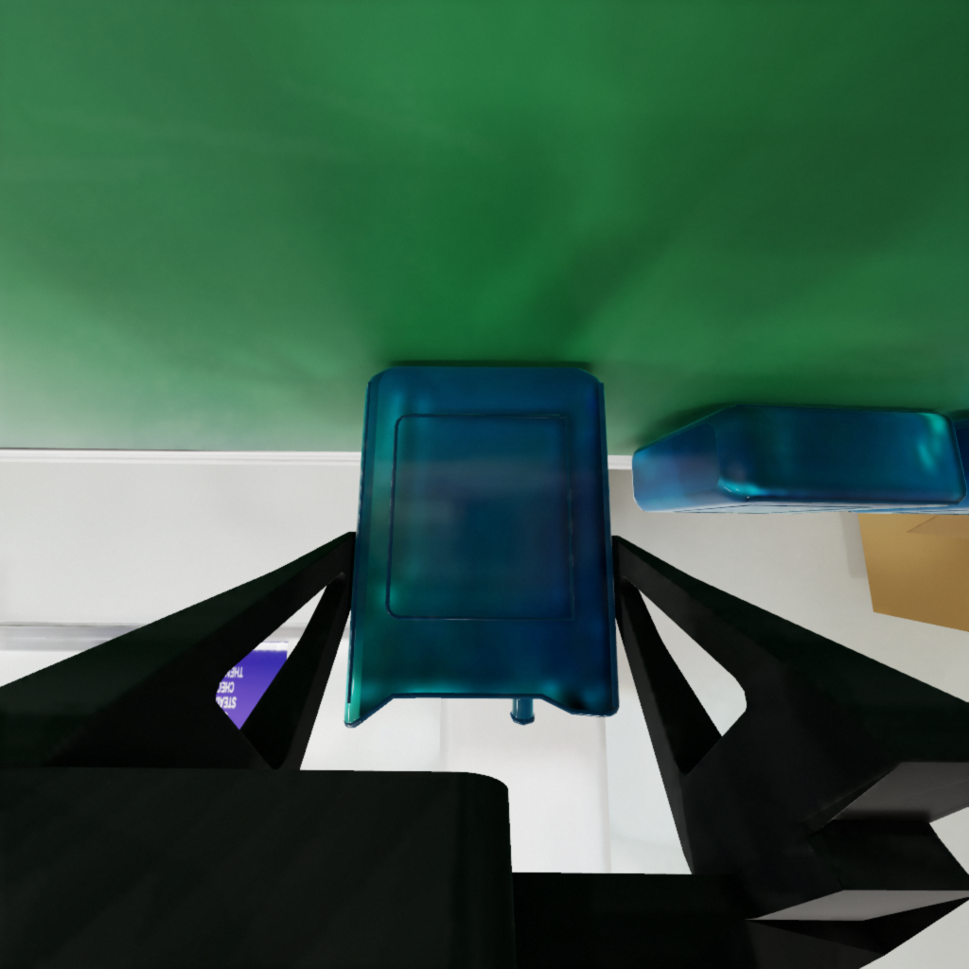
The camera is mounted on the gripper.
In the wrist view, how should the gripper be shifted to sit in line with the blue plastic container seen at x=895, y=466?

19.5 cm to the right; 1.0 cm up

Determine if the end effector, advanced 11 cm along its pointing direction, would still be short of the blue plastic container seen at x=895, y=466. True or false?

false

